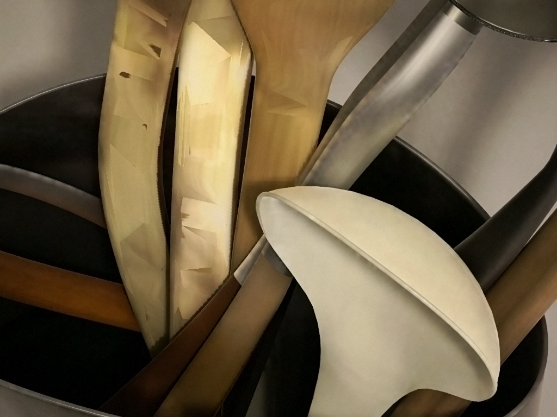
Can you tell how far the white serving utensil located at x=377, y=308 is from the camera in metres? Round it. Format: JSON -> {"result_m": 0.61}
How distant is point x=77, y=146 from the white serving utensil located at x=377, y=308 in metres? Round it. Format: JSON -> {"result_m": 0.12}
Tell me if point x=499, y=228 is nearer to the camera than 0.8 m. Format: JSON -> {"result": true}
